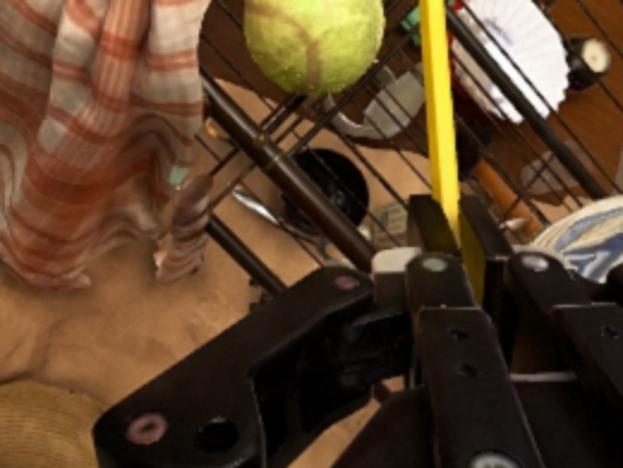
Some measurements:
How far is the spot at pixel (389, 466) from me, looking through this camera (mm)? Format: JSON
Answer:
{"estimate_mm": 83}
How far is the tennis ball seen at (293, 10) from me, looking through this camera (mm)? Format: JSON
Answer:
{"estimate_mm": 260}
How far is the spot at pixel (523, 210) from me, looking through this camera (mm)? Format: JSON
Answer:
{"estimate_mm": 719}
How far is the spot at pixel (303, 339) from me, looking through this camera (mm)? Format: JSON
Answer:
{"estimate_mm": 108}
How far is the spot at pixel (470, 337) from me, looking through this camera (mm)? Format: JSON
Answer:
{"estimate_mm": 96}
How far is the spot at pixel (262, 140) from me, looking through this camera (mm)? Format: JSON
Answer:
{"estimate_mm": 294}
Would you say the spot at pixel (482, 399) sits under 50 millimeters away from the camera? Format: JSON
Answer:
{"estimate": false}
